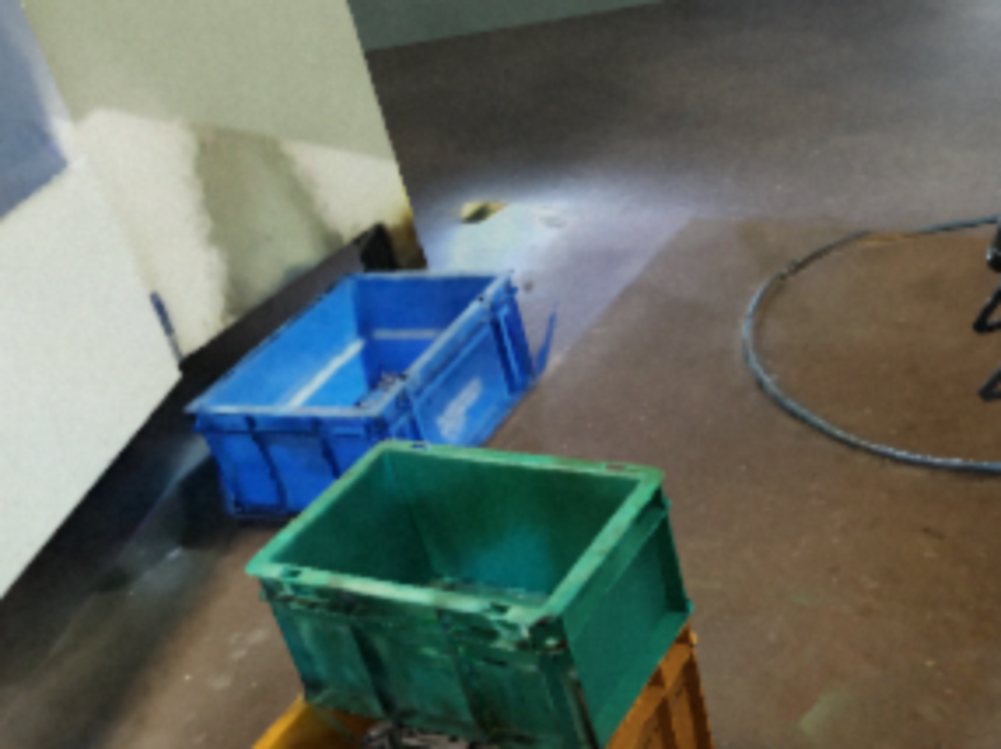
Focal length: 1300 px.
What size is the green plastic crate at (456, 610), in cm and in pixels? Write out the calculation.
True span ≈ 36.9 cm
Opposite edges: (256, 576), (685, 623)
Span in the image = √((685 - 256)² + (623 - 576)²) = 432 px
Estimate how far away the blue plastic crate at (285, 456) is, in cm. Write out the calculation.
True span ≈ 48.2 cm
Opposite edges: (206, 439), (521, 318)
Span in the image = √((521 - 206)² + (439 - 318)²) = 337 px
Distance = focal length · true span / span in the image = 1300 · 48.2 / 337 = 185.9 cm
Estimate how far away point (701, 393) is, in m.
1.865
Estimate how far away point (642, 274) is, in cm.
226.9
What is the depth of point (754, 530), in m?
1.554
